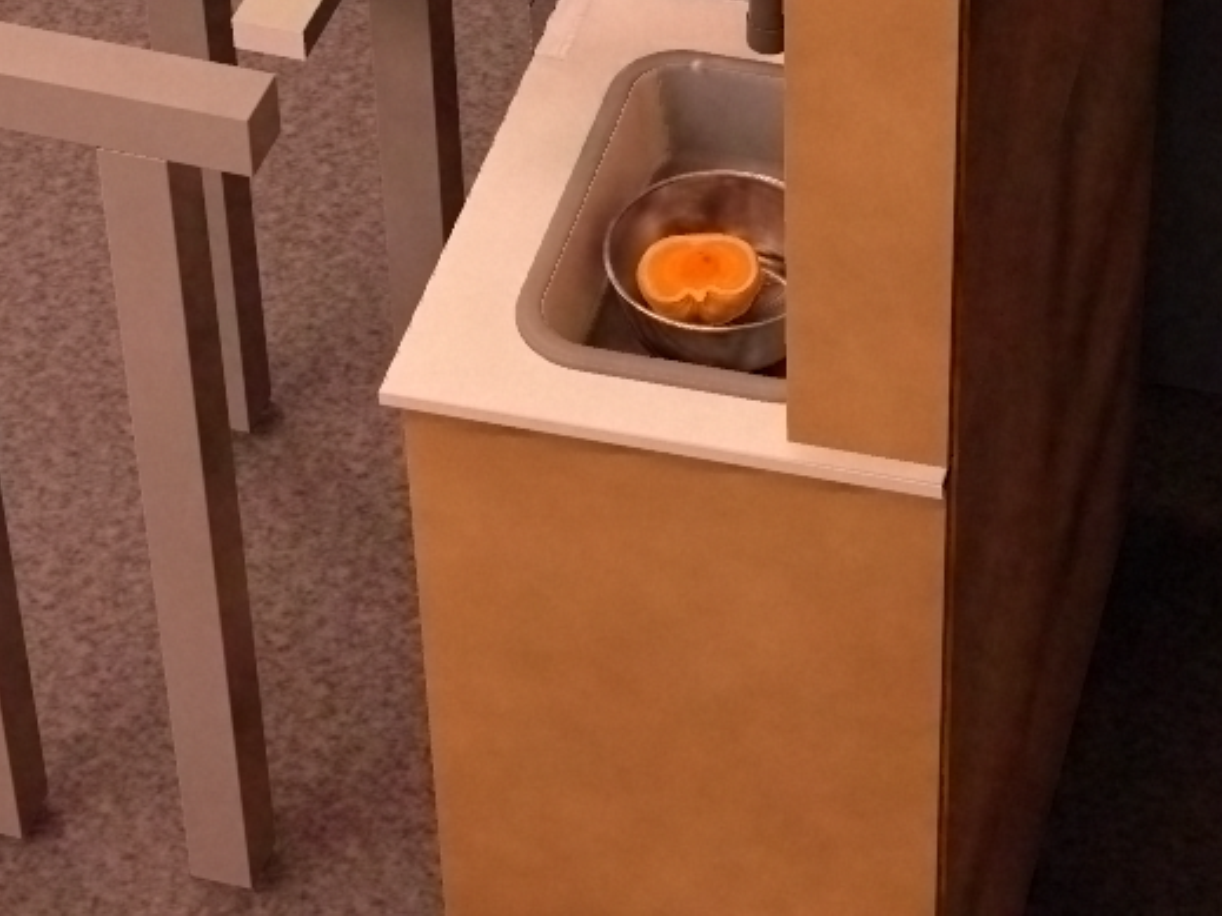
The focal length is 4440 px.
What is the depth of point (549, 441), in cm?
217.7
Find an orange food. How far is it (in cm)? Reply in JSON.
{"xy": [679, 274], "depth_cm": 227.6}
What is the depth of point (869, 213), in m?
2.04
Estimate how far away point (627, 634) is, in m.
2.26
